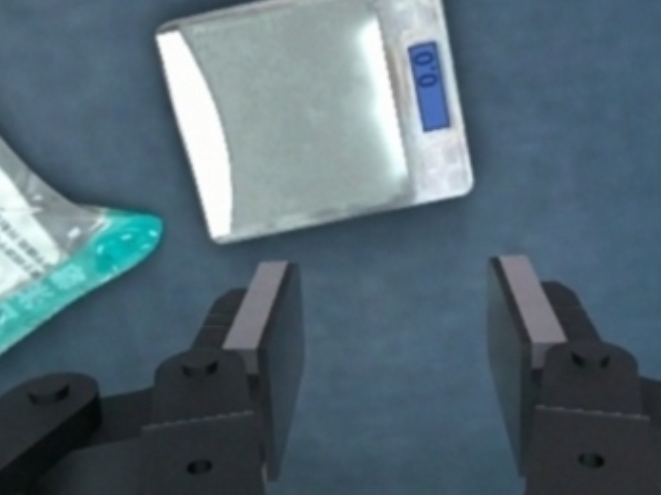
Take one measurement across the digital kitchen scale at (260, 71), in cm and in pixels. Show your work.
Real size ≈ 12.5 cm
Opposite edges: (181, 134), (455, 76)
Size in pixels = √((455 - 181)² + (134 - 76)²) = 280 px
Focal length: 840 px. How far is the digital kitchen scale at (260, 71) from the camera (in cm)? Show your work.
Distance = focal length · real size / size in pixels = 840 · 12.5 / 280 = 37.5 cm
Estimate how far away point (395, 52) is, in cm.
36.5
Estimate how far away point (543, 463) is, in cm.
8.3
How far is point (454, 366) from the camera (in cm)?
43.1
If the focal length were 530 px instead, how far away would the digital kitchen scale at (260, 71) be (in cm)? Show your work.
Distance = focal length · real size / size in pixels = 530 · 12.5 / 280 = 23.7 cm
